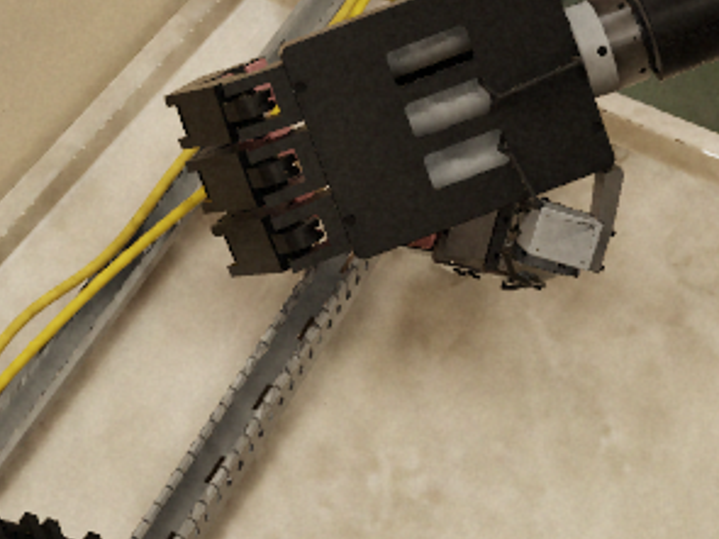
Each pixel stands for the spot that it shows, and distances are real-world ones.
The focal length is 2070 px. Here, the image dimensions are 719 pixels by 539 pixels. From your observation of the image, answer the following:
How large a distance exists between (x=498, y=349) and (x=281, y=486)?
145mm

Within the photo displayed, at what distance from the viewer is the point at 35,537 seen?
0.839m

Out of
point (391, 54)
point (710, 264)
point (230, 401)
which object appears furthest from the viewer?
point (710, 264)

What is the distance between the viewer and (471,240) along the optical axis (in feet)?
3.509

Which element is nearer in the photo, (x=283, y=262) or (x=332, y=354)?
(x=283, y=262)

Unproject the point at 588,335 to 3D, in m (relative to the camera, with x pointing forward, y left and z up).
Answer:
(1.114, -0.123, -0.035)

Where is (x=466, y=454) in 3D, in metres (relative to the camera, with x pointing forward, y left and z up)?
(1.061, -0.055, -0.095)

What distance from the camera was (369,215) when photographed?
974 mm

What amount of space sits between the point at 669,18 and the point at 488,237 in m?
0.159

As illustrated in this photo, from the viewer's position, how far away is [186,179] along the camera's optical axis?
1154 mm

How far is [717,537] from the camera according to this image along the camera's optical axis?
1032mm

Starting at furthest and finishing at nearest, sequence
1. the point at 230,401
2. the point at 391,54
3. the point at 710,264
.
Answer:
the point at 710,264, the point at 230,401, the point at 391,54

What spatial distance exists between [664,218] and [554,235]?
214 mm

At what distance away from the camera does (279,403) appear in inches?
41.72

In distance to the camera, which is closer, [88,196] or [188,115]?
[188,115]

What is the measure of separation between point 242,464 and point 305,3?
12.95 inches

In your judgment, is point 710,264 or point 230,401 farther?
point 710,264

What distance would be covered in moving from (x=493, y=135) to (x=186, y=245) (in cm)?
23.6

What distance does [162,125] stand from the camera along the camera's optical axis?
120.9 centimetres

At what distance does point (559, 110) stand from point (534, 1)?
52mm

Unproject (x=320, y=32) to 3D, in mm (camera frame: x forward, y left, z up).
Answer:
(963, 18, 110)

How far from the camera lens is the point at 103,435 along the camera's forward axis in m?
1.064

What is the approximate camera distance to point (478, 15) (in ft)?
3.159
